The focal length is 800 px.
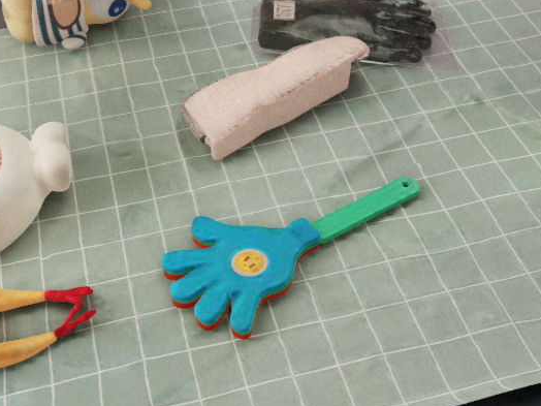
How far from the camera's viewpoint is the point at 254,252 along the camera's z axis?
72.9 cm

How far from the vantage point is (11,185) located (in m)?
0.757

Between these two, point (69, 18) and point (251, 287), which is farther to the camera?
point (69, 18)

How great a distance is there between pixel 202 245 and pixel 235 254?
0.127 feet

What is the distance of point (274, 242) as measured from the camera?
2.421ft

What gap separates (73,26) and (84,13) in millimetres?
20

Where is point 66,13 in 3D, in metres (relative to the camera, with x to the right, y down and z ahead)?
(-0.244, -0.226, 0.945)

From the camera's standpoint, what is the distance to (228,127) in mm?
825

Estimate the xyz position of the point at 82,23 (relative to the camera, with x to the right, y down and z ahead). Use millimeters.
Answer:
(-231, -221, 970)

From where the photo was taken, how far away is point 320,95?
0.887 m

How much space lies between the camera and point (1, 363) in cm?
66.0

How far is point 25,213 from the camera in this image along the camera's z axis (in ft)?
2.509

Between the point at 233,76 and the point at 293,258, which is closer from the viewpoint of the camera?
the point at 293,258

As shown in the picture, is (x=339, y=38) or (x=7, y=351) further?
(x=339, y=38)

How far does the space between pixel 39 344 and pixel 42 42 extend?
446 mm

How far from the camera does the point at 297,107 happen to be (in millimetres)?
873

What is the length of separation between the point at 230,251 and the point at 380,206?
0.510 feet

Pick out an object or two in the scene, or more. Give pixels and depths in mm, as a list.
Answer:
- black glove (410, 38): 950 mm
- blue hand clapper (223, 264): 719 mm
